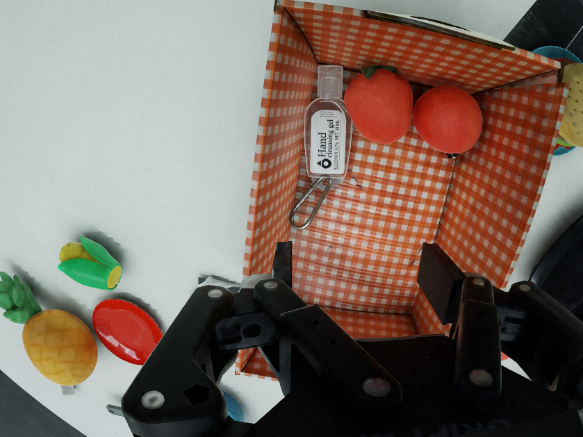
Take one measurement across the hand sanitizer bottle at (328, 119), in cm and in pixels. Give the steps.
Real size ≈ 11.8 cm
Edges: (314, 217), (337, 65)
Size in pixels = √((337 − 314)² + (217 − 65)²) = 154 px
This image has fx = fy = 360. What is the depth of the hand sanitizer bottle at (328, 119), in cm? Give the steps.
Depth = focal length × real size / size in pixels = 360 × 11.8 / 154 = 27.6 cm
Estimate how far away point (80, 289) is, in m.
0.378
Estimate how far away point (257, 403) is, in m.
0.417
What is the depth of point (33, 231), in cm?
35.5
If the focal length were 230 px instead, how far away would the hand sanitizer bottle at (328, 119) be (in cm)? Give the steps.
Depth = focal length × real size / size in pixels = 230 × 11.8 / 154 = 17.6 cm
